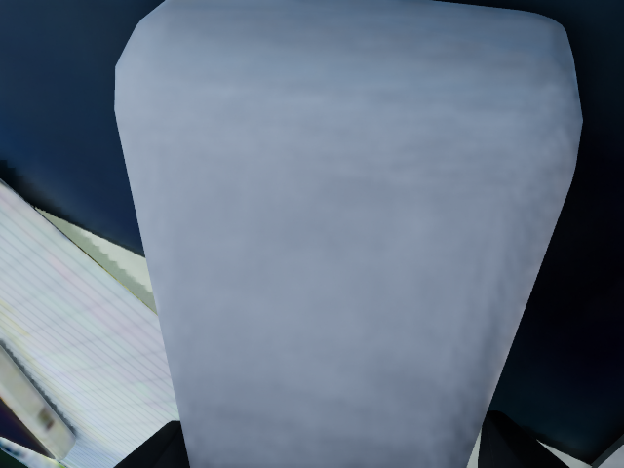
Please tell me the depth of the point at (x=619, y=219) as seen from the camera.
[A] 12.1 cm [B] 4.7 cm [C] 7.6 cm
[C]
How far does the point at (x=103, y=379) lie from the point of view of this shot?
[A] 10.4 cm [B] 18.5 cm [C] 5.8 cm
[B]
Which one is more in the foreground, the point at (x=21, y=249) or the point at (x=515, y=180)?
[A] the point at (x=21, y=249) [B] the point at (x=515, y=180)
[B]
